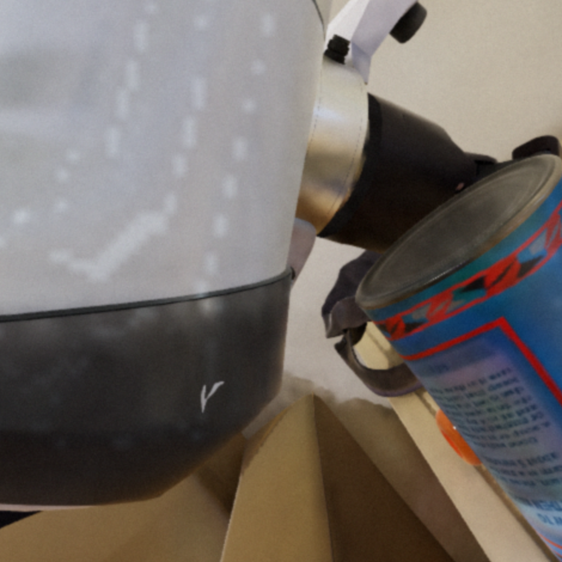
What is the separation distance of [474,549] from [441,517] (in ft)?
0.21

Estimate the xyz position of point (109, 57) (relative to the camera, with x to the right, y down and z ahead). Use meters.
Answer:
(-0.027, -0.035, 0.086)

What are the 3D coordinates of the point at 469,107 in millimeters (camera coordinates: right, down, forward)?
(228, -211, 615)

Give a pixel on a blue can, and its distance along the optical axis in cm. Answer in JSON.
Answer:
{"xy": [514, 322], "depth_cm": 12.9}

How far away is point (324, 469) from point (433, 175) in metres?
0.30

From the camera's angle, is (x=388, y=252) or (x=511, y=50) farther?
(x=511, y=50)

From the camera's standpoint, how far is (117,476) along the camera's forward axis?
0.09 m

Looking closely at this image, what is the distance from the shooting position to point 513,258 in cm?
12.5

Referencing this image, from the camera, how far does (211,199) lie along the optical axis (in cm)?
9.5

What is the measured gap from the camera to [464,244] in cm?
14.3

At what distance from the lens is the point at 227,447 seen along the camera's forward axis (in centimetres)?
61.0

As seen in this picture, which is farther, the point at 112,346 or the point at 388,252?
the point at 388,252

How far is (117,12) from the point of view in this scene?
0.09 metres

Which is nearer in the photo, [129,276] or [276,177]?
[129,276]

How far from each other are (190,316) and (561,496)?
120 mm

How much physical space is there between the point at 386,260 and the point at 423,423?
15.2 cm

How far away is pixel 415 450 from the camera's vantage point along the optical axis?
685 millimetres

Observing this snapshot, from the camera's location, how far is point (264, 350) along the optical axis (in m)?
0.11
